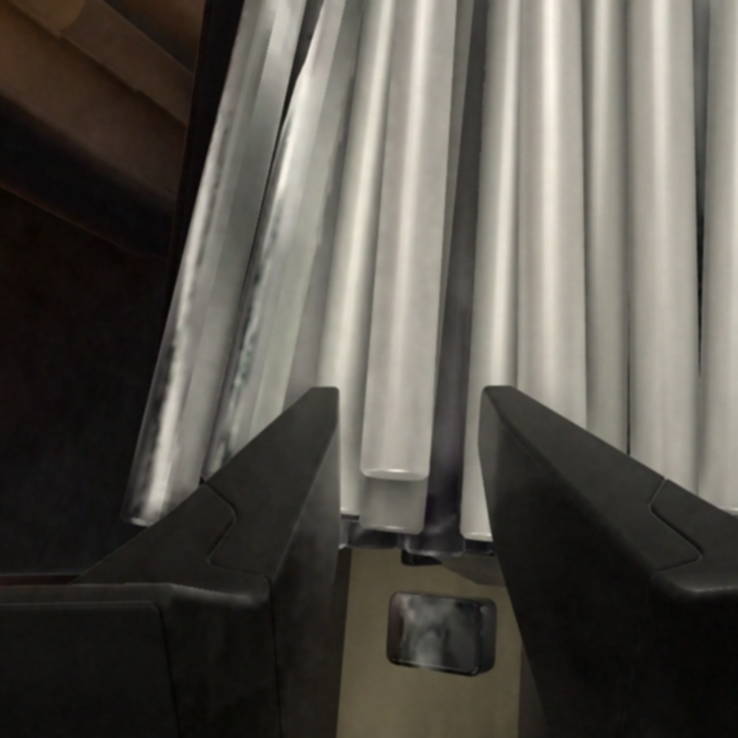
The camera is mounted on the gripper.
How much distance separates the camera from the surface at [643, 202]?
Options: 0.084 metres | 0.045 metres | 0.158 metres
0.158 metres
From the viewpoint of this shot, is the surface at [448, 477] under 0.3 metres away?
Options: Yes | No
Yes
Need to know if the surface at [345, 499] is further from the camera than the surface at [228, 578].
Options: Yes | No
Yes
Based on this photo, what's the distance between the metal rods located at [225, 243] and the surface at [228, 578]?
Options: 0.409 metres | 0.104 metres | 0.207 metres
0.104 metres
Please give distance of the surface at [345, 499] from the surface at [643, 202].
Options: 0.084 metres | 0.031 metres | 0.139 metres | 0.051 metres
0.084 metres
